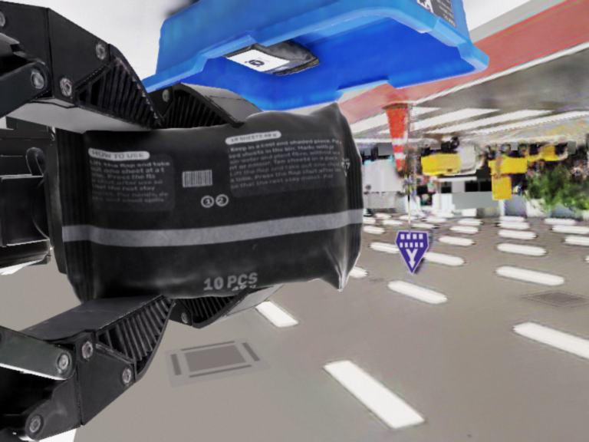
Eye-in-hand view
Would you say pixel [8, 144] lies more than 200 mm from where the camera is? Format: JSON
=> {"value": true}
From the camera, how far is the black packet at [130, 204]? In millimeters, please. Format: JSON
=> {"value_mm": 164}
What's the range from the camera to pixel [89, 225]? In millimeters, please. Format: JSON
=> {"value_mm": 174}
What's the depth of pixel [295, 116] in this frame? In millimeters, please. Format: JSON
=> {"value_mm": 186}
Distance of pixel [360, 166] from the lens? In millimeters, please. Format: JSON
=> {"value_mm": 204}
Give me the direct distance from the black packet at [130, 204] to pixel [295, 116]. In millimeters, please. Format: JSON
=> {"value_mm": 75}
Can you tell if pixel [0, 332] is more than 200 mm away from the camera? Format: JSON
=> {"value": false}
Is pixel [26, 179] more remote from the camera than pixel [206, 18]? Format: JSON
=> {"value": false}
